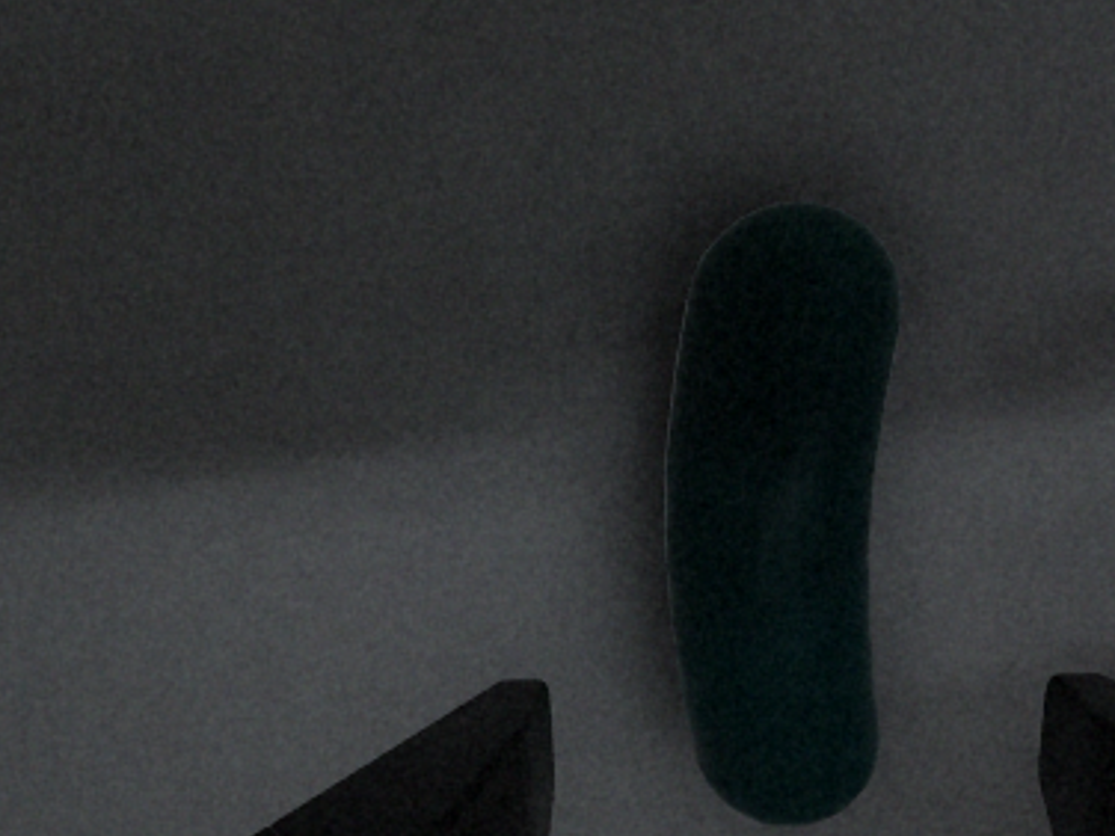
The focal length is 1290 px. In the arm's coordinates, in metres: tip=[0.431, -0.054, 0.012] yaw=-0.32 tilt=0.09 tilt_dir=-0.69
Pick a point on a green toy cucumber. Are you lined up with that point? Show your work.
Green toy cucumber: at (757, 475)
Going straight down, the gripper lands at: (748, 591)
Error right in the picture: about 0.001 m
Error up in the picture: about 0.013 m
Picture right, in the arm's axes = (cos(yaw), sin(yaw)) = (cos(-0.32), sin(-0.32)) = (0.949, -0.315)
Picture up, in the arm's axes = (-sin(yaw), cos(yaw)) = (0.315, 0.949)
Move = error right * picture right + error up * picture up = 0.001 * (0.949, -0.315) + 0.013 * (0.315, 0.949) = (0.005, 0.012) m
Goal = tip + move = (0.431, -0.054) + (0.005, 0.012) = (0.436, -0.042) m
Length of the move = sqrt(0.005^2 + 0.012^2) = 0.013 m
Lined up (within 0.02 m)? 0.013 < 0.02, so yes
